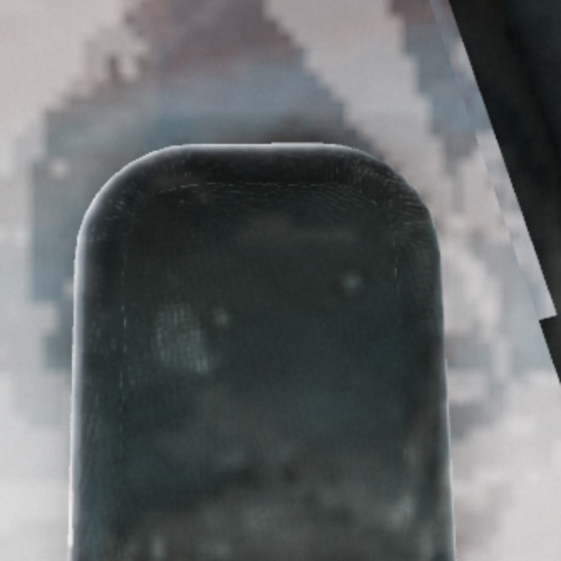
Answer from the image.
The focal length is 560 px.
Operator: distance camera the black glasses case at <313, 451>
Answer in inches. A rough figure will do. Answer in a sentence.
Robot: The z-distance from the camera to the black glasses case at <313, 451> is 3 in.
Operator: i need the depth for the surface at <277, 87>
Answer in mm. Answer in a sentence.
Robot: From where the picture was taken, the surface at <277, 87> is about 134 mm away.
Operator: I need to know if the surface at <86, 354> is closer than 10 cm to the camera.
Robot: yes
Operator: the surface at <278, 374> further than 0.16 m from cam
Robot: no
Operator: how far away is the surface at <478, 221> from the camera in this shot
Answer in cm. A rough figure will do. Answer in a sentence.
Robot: From the lens, the surface at <478, 221> is about 13 cm away.
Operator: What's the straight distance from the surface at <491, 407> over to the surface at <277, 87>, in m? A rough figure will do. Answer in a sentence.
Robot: distance from the surface at <491, 407> to the surface at <277, 87> is roughly 0.09 m
